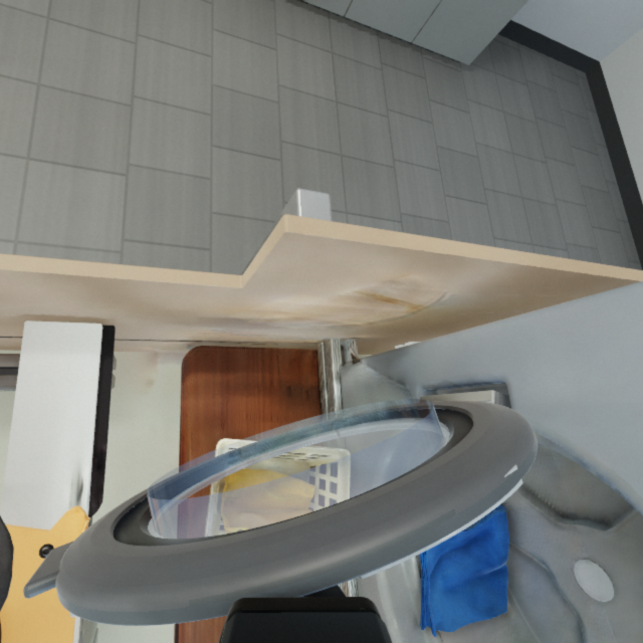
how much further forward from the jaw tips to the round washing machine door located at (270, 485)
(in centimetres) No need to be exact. It's 1 cm.
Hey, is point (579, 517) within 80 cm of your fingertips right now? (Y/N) Y
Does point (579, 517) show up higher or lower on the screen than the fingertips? In the photo, point (579, 517) appears higher than the fingertips.
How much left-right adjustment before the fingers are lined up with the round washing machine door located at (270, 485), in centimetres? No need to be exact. Around 1 cm to the left.
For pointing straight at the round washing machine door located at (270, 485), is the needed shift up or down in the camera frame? In the picture, up.
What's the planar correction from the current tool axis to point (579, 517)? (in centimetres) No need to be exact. Move 24 cm to the right and 5 cm down.
